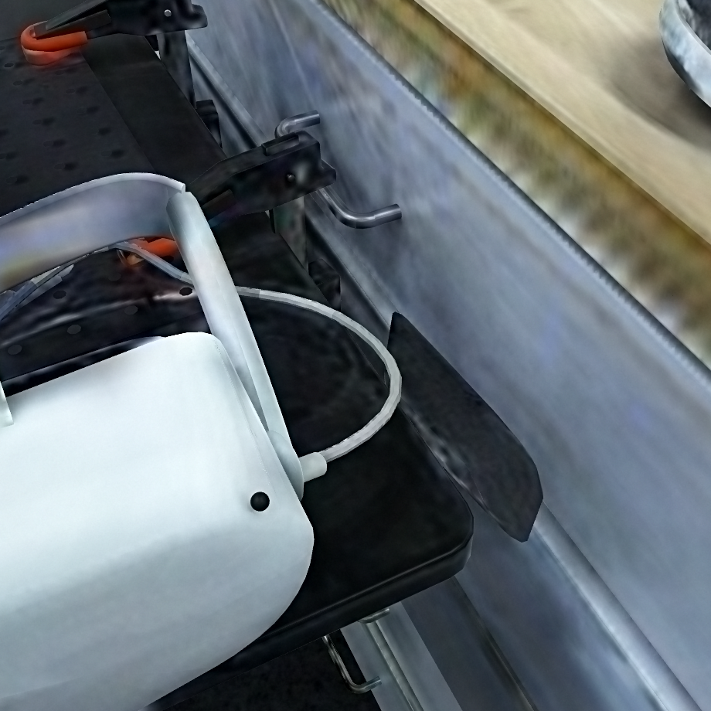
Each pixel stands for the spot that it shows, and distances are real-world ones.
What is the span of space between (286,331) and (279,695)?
2.524ft

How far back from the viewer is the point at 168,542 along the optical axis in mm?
222

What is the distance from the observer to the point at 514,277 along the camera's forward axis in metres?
0.363

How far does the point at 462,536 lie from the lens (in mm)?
311

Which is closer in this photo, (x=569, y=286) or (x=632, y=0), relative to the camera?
(x=569, y=286)

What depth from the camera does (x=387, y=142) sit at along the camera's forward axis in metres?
0.435

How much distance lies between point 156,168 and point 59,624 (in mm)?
313

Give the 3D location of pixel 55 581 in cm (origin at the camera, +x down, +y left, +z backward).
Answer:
(5.4, 7.2, -21.0)

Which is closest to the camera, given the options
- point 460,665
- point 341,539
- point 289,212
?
point 341,539

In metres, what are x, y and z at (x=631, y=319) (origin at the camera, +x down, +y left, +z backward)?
(-0.012, -0.094, -0.298)

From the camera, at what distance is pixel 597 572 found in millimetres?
385

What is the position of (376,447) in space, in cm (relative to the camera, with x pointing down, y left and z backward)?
(3.6, -0.8, -33.9)

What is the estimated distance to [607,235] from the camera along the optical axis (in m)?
0.288

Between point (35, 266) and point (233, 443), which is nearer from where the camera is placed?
point (233, 443)

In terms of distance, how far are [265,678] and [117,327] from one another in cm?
78.5

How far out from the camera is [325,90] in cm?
48.9

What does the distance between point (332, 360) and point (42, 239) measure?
0.125 metres

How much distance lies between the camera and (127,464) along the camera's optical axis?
23.3cm

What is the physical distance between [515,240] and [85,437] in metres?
0.193

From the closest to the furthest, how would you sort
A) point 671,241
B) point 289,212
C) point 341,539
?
point 671,241 < point 341,539 < point 289,212

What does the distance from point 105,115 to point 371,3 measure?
0.180 m

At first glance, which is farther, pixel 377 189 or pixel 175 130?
pixel 175 130

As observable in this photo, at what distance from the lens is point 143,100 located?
0.526 meters
